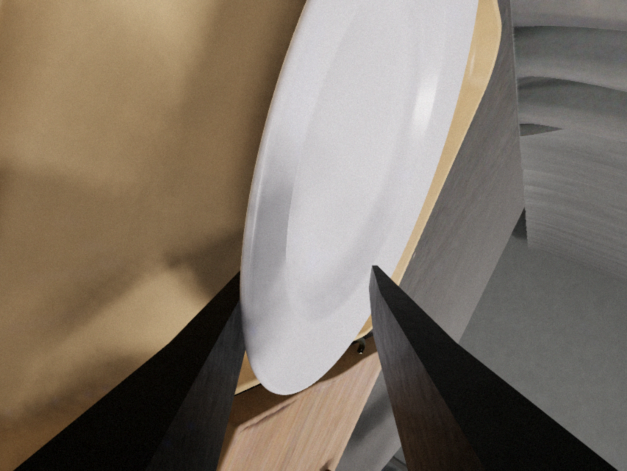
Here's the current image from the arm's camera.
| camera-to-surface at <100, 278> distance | 5 inches |
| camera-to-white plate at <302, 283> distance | 7 inches |
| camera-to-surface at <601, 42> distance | 15 inches |
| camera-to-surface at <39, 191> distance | 4 inches |
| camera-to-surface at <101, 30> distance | 4 inches |
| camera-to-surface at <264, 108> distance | 6 inches |
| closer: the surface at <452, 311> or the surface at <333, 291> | the surface at <333, 291> |
